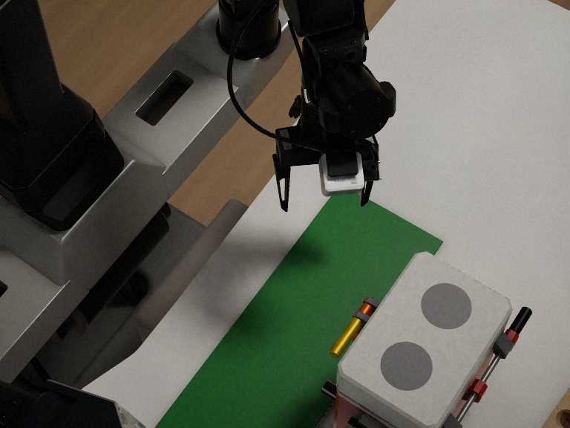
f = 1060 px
[INFO] the lid at pixel (x=421, y=374) to the hinge rod at pixel (x=518, y=325) straight line: 13.5 cm
[INFO] farther one between the spot at (x=517, y=296) and the pin at pixel (x=347, y=337): The spot at (x=517, y=296)
[INFO] camera range to the lid at pixel (x=421, y=374): 101.1 cm
[INFO] the hinge rod at pixel (x=518, y=325) camera depth: 108.2 cm
[INFO] the spot at (x=50, y=423) depth from viewpoint: 88.0 cm
[INFO] the spot at (x=186, y=236)/the spot at (x=190, y=390) farther from lens: The spot at (x=186, y=236)
[INFO] the spot at (x=505, y=55) distance from viewpoint: 144.8 cm
